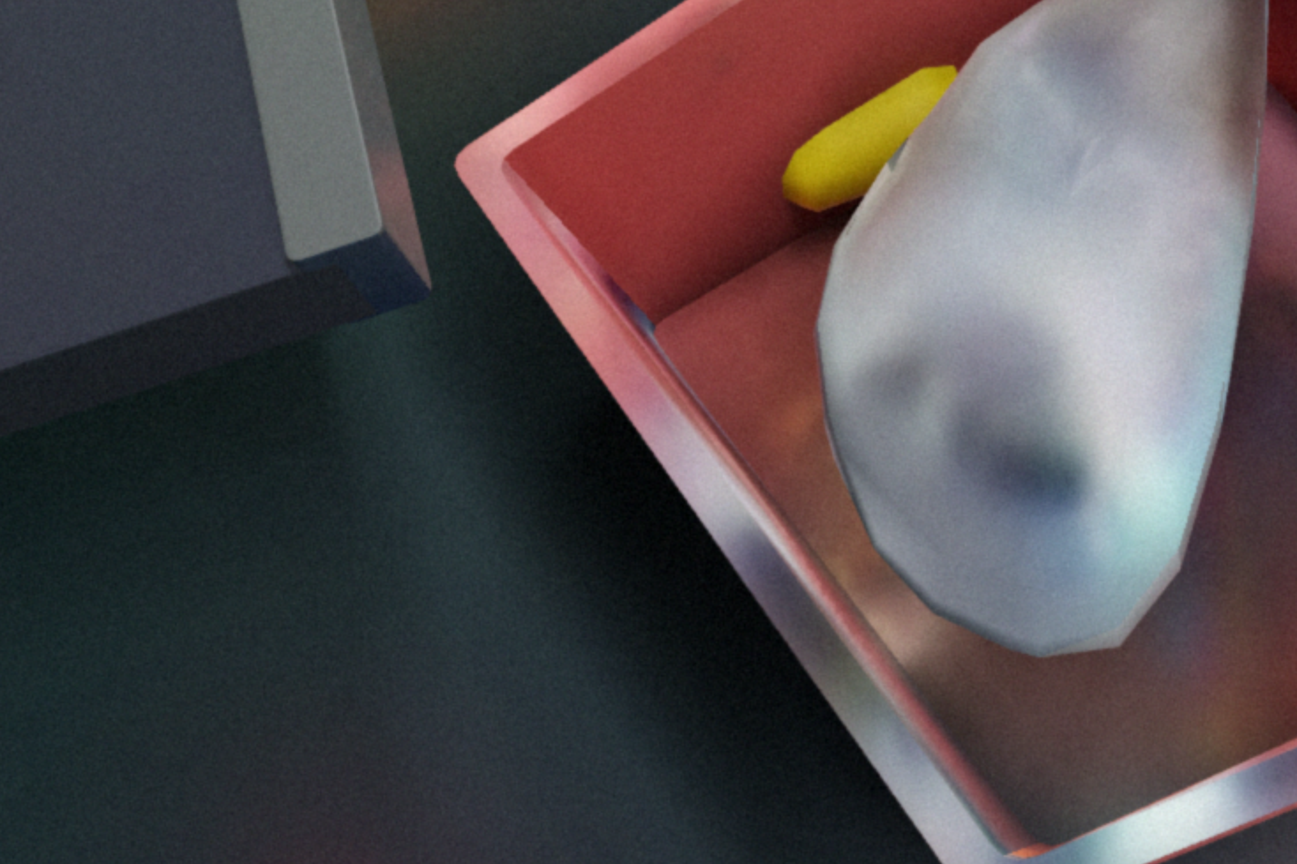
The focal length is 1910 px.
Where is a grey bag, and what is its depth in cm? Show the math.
Location: (985, 446)
Endpoints: (844, 229), (1242, 295)
Size in pixels = √((1242 - 844)² + (295 - 229)²) = 403 px
True size ≈ 4.5 cm
Depth = focal length × true size / size in pixels = 1910 × 4.5 / 403 = 21.3 cm
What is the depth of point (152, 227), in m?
0.206
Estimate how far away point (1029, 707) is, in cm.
24.9
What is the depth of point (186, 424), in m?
0.291
